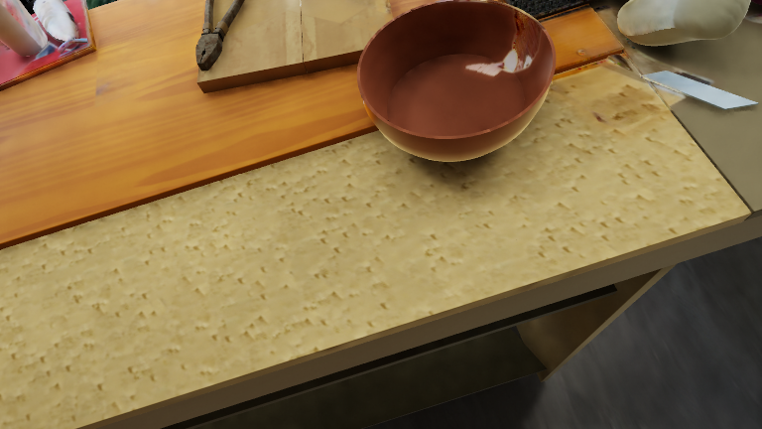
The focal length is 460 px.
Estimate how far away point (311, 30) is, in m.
0.572
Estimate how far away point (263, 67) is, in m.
0.552
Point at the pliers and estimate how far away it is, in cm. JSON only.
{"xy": [212, 47], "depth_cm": 56.4}
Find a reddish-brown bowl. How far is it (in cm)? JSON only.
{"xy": [461, 99], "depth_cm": 50.1}
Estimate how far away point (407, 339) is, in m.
0.460
